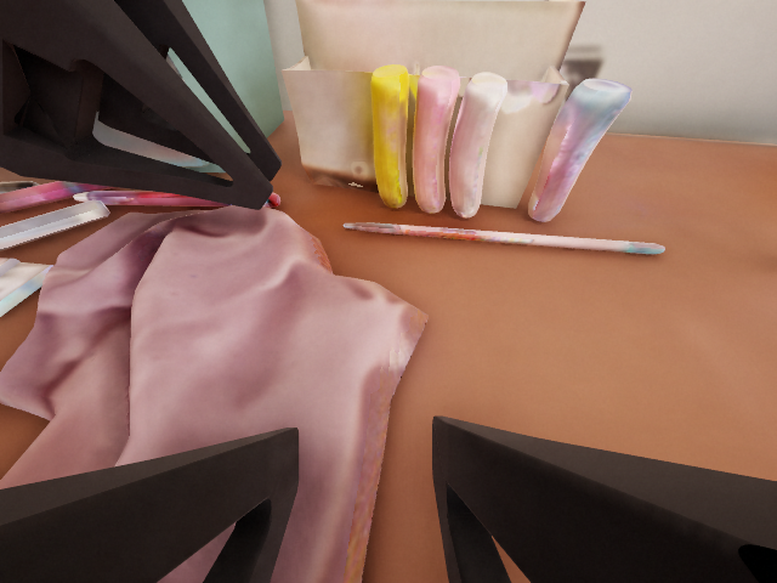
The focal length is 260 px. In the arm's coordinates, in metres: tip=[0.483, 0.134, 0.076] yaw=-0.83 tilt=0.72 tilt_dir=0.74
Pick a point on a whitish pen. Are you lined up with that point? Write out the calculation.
Whitish pen: at (52, 224)
Spot straight below the gripper: (369, 464)
Offset right in the image ≈ -0.191 m
Offset up in the image ≈ 0.118 m
Image right, in the arm's axes = (cos(yaw), sin(yaw)) = (cos(-0.83), sin(-0.83)) = (0.675, -0.738)
Image up, in the arm's axes = (-sin(yaw), cos(yaw)) = (0.738, 0.675)
Move = offset right × image right + offset up × image up = -0.191 × (0.675, -0.738) + 0.118 × (0.738, 0.675) = (-0.042, 0.221) m
New position = tip + move = (0.483, 0.134) + (-0.042, 0.221) = (0.441, 0.355) m
Distance to move = √((-0.042)² + 0.221²) = 0.225 m
Lined up (within 0.02 m)? 0.225 ≥ 0.02, so no
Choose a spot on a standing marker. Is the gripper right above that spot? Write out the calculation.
Standing marker: at (588, 129)
Spot straight below the gripper: (369, 464)
Offset right in the image ≈ 0.096 m
Offset up in the image ≈ 0.121 m
Image right, in the arm's axes = (cos(yaw), sin(yaw)) = (cos(-0.83), sin(-0.83)) = (0.675, -0.738)
Image up, in the arm's axes = (-sin(yaw), cos(yaw)) = (0.738, 0.675)
Move = offset right × image right + offset up × image up = 0.096 × (0.675, -0.738) + 0.121 × (0.738, 0.675) = (0.154, 0.011) m
New position = tip + move = (0.483, 0.134) + (0.154, 0.011) = (0.637, 0.145) m
Distance to move = √(0.154² + 0.011²) = 0.154 m
Lined up (within 0.02 m)? 0.154 ≥ 0.02, so no
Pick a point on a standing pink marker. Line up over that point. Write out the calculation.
Standing pink marker: at (427, 171)
Spot straight below the gripper: (369, 464)
Offset right in the image ≈ 0.028 m
Offset up in the image ≈ 0.136 m
Image right, in the arm's axes = (cos(yaw), sin(yaw)) = (cos(-0.83), sin(-0.83)) = (0.675, -0.738)
Image up, in the arm's axes = (-sin(yaw), cos(yaw)) = (0.738, 0.675)
Move = offset right × image right + offset up × image up = 0.028 × (0.675, -0.738) + 0.136 × (0.738, 0.675) = (0.119, 0.071) m
New position = tip + move = (0.483, 0.134) + (0.119, 0.071) = (0.602, 0.205) m
Distance to move = √(0.119² + 0.071²) = 0.139 m
Lined up already (within 0.02 m)? 0.139 ≥ 0.02, so no
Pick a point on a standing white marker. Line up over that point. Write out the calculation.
Standing white marker: at (474, 123)
Spot straight below the gripper: (369, 464)
Offset right in the image ≈ 0.046 m
Offset up in the image ≈ 0.129 m
Image right, in the arm's axes = (cos(yaw), sin(yaw)) = (cos(-0.83), sin(-0.83)) = (0.675, -0.738)
Image up, in the arm's axes = (-sin(yaw), cos(yaw)) = (0.738, 0.675)
Move = offset right × image right + offset up × image up = 0.046 × (0.675, -0.738) + 0.129 × (0.738, 0.675) = (0.126, 0.053) m
New position = tip + move = (0.483, 0.134) + (0.126, 0.053) = (0.609, 0.187) m
Distance to move = √(0.126² + 0.053²) = 0.137 m
Lined up already (within 0.02 m)? 0.137 ≥ 0.02, so no
